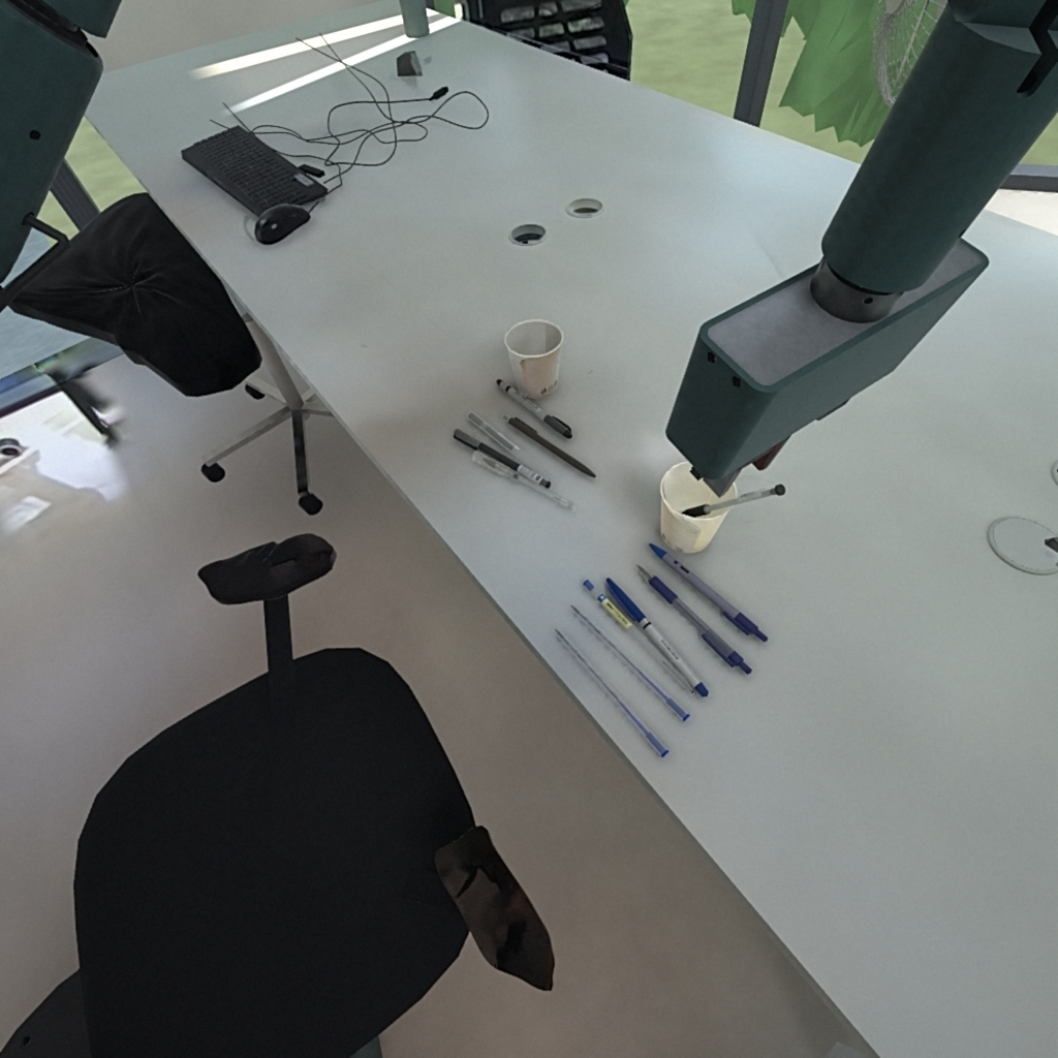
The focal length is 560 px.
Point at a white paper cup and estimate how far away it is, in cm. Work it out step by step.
Location: (533, 358)
Endpoints: (533, 319), (533, 397)
Size in the image = 397 - 319 = 78 px
True size ~ 9.3 cm
Depth = focal length * true size / size in the image = 560 * 9.3 / 78 = 66.8 cm
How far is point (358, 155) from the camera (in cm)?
112.2
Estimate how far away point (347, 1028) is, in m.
0.595
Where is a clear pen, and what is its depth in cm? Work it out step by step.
Location: (663, 664)
Endpoints: (584, 580), (694, 693)
Size in the image = sqrt((694 - 584)**2 + (693 - 580)**2) = 158 px
True size ~ 14.1 cm
Depth = focal length * true size / size in the image = 560 * 14.1 / 158 = 50.0 cm
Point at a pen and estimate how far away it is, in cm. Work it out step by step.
Location: (726, 656)
Endpoints: (635, 565), (748, 673)
Size in the image = sqrt((748 - 635)**2 + (673 - 565)**2) = 156 px
True size ~ 13.9 cm
Depth = focal length * true size / size in the image = 560 * 13.9 / 156 = 49.9 cm
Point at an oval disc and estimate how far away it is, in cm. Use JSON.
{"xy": [1007, 534], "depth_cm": 54.9}
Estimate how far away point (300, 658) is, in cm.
85.1
